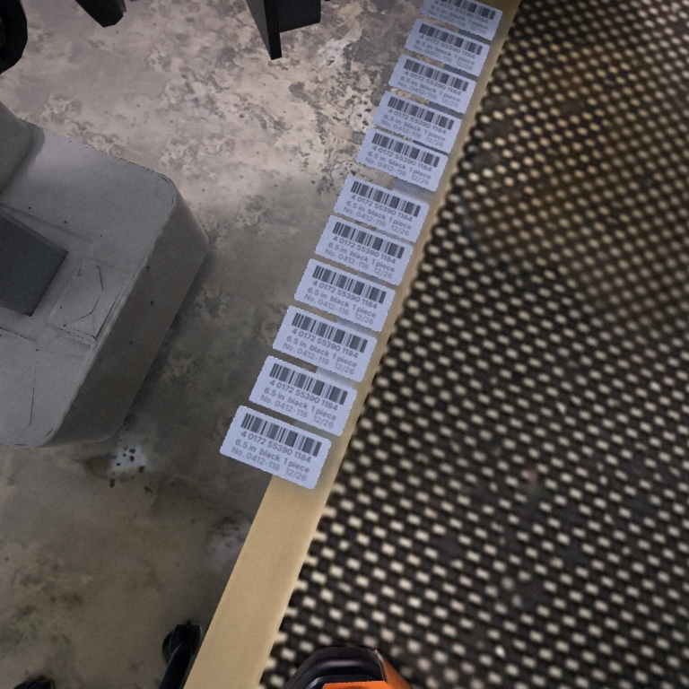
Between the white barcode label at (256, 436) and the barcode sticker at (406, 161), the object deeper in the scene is the barcode sticker.
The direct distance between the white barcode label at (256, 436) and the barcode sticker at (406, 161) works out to 11.7 centimetres.
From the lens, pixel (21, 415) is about 58.5 centimetres away.
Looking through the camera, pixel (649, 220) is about 15.1 centimetres away.
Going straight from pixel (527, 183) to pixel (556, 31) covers 7.6 centimetres.
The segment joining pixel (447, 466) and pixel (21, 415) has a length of 70.1 centimetres.
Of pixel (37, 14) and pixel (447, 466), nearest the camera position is pixel (447, 466).
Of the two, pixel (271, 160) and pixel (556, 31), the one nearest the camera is pixel (556, 31).
